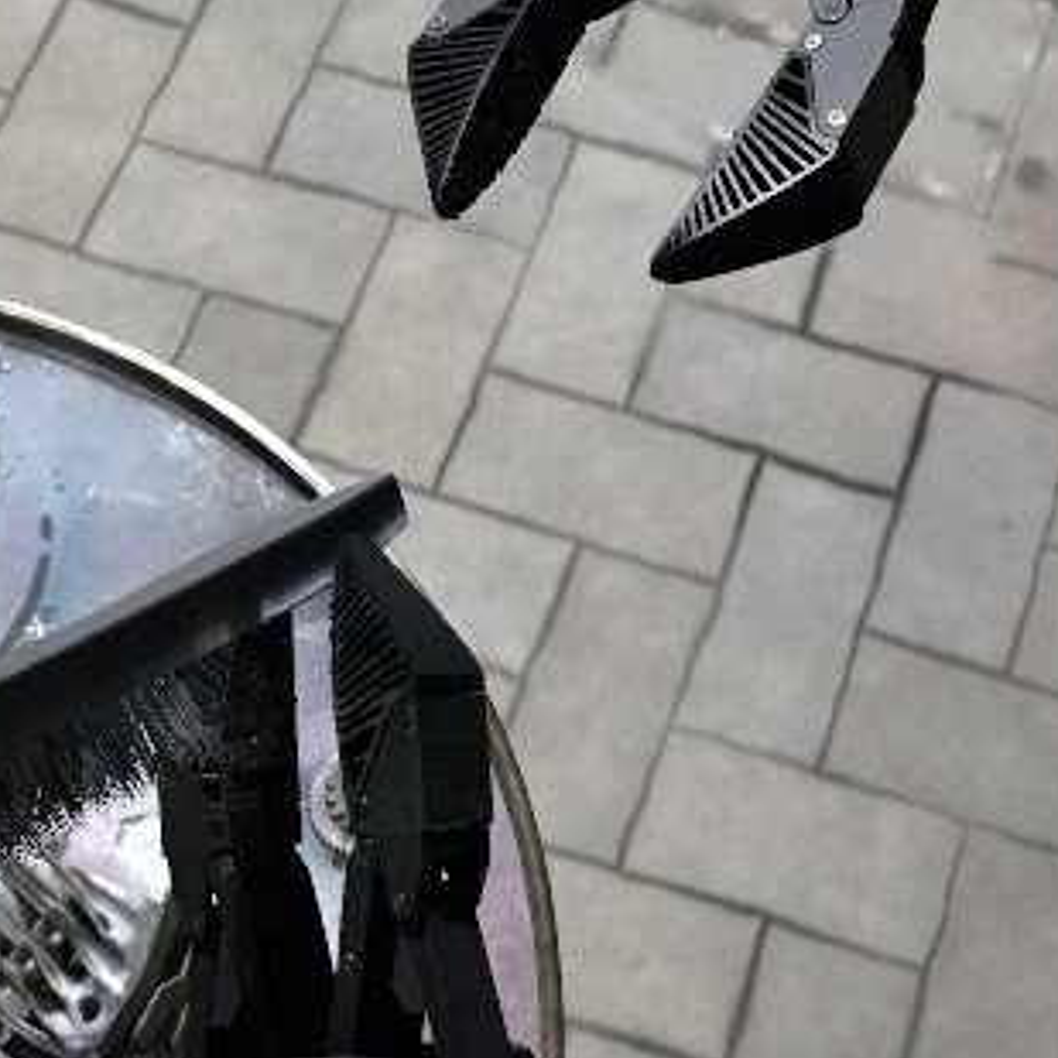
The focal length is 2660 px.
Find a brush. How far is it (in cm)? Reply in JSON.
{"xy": [1, 744], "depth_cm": 56.1}
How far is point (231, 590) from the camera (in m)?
0.628
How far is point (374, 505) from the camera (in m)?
0.689
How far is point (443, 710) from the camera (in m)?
0.640
